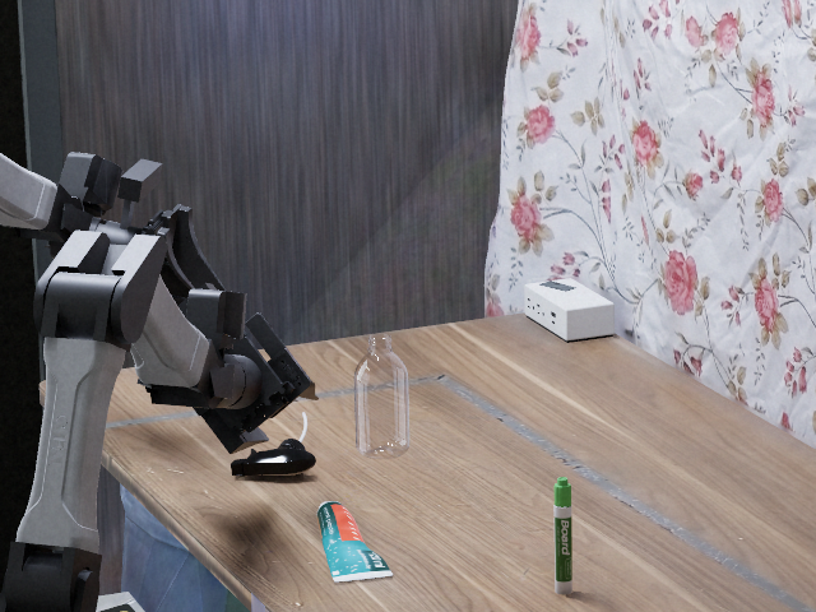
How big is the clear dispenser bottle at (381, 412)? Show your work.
Actual size ~ 14.2 cm
Opposite edges: (381, 333), (381, 458)
Size in pixels = 458 - 333 = 125 px
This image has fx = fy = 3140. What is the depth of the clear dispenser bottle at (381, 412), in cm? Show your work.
Depth = focal length * actual size / size in pixels = 3140 * 14.2 / 125 = 356.7 cm
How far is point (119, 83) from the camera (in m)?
5.122
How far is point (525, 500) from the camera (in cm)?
342.3
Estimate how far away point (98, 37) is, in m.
5.090
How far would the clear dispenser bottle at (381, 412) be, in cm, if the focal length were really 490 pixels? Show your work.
Depth = focal length * actual size / size in pixels = 490 * 14.2 / 125 = 55.7 cm
